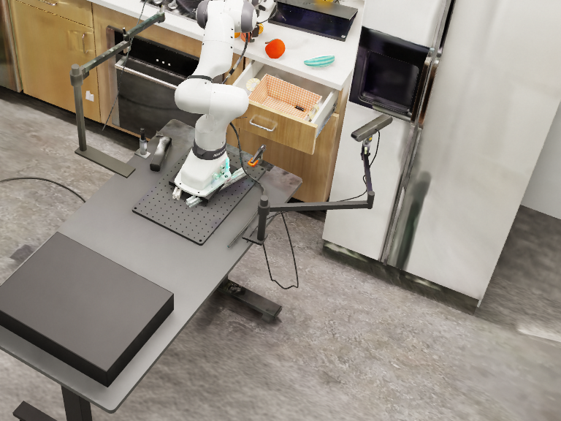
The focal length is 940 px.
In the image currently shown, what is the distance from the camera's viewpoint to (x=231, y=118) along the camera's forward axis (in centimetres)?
325.6

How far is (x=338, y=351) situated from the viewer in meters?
4.01

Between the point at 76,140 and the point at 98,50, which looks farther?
the point at 76,140

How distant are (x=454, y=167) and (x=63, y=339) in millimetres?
1660

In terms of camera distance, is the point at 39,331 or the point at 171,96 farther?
the point at 171,96

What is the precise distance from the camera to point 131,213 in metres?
3.38

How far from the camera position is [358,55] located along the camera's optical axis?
3.51 m

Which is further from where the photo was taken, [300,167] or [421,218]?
[300,167]

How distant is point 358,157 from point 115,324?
4.468ft

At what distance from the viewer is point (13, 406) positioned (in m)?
3.71

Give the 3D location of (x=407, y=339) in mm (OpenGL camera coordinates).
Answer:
(553, -562, -4081)

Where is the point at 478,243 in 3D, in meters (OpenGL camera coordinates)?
(0.822, -0.138, -3.876)

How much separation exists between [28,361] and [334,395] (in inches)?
55.46

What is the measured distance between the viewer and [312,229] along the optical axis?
176.10 inches

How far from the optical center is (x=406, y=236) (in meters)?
4.03

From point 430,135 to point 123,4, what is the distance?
4.881 feet

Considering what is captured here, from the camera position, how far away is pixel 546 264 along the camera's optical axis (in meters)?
4.44
